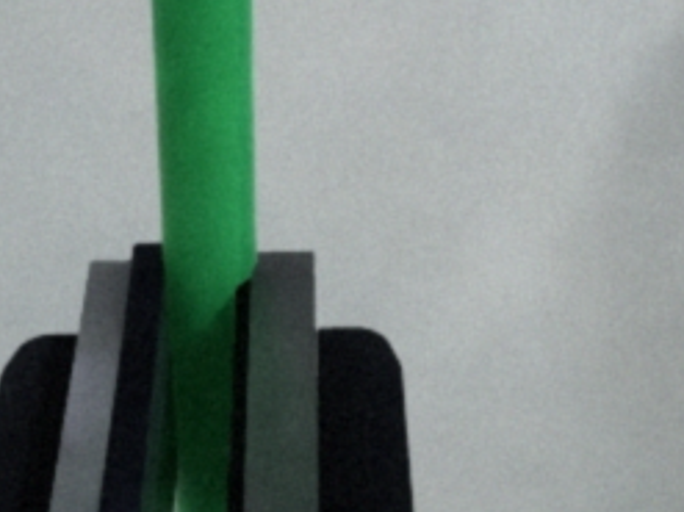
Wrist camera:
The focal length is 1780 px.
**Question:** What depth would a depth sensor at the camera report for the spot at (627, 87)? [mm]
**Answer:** 362

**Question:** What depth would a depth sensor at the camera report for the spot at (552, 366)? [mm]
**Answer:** 330

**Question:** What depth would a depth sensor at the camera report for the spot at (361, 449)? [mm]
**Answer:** 139

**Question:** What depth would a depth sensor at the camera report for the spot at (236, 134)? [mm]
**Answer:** 143

